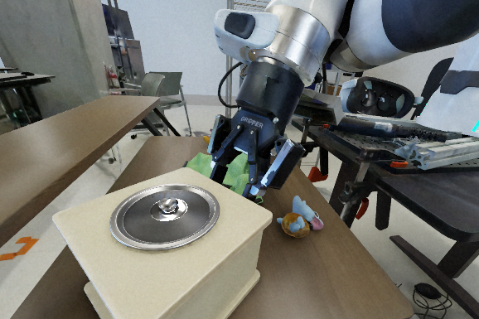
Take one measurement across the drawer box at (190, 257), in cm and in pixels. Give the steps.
Actual size ≈ 21.0 cm
Endpoints: (97, 312), (269, 211)
Size in pixels = √((269 - 97)² + (312 - 211)²) = 199 px
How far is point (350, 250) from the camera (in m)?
0.321
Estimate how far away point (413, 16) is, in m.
0.163
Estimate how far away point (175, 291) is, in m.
0.134
